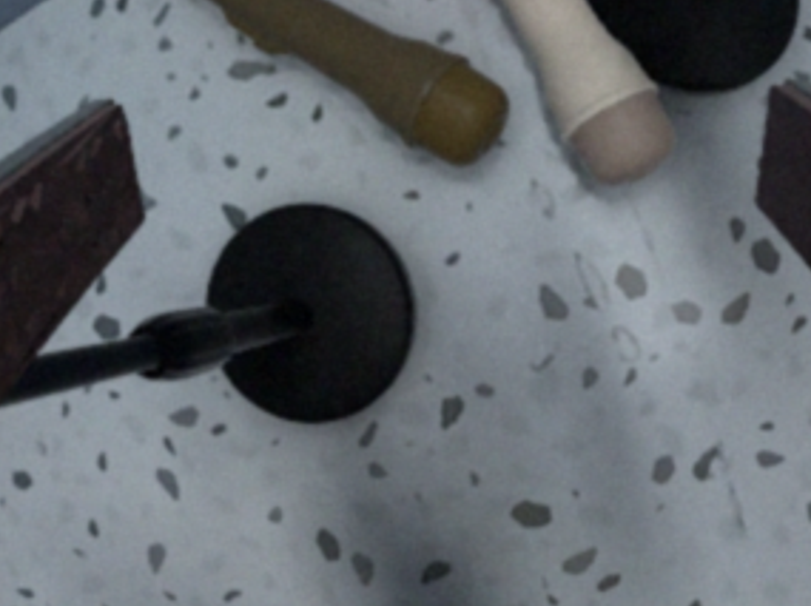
<question>How much does the wrist need to advance for the fingertips to be even with the brown microphone at pixel column 416, row 89? Use centimeters. Reply in plain English.</question>
<answer>Along the gripper's pointing direction, the brown microphone at pixel column 416, row 89 lies ahead of the fingertips by 20.7 cm.</answer>
<question>Looking at the fingertips, which is closer: the black stand at pixel column 334, row 348 or the cream microphone at pixel column 599, row 123? Reply in plain English.</question>
<answer>Given the black stand at pixel column 334, row 348 and the cream microphone at pixel column 599, row 123, the closer one to the gripper is the cream microphone.</answer>
<question>what correction lines the end effector up with the spot at pixel column 655, row 519? horizontal and vertical
Use centimeters. Reply in plain English.</question>
<answer>Getting the TCP in line with the spot at pixel column 655, row 519 takes 10.5 cm to the right and 24.6 cm down.</answer>
<question>What's the move from fingertips to the spot at pixel column 314, row 357, per gripper axis? Use centimeters. Reply in plain English.</question>
<answer>To bring the fingertips to the spot at pixel column 314, row 357, the gripper must move 6.8 cm to the left, 17.4 cm down and 18.0 cm forward.</answer>
